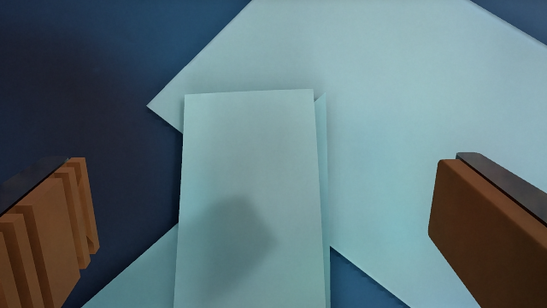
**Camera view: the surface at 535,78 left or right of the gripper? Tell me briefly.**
Should be right.

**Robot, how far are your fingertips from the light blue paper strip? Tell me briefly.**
My estimate: 52 mm.

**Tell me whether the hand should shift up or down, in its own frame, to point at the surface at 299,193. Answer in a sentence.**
You'd move down.

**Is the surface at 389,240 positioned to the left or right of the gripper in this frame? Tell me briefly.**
Hmm, right.

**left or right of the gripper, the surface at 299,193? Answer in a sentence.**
The answer is right.

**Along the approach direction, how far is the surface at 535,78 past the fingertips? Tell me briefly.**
Roughly 79 mm ahead of the tips.

